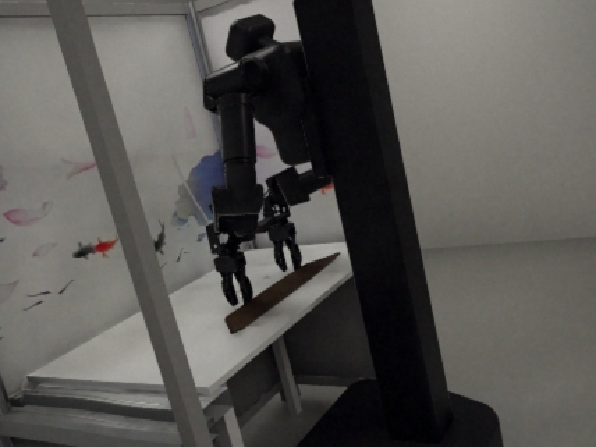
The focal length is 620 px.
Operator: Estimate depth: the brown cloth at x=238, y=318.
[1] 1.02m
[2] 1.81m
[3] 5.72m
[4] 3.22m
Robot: [2] 1.81m
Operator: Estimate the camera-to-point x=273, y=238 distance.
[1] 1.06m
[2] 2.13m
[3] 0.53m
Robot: [2] 2.13m
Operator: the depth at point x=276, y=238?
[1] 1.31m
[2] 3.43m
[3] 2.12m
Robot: [3] 2.12m
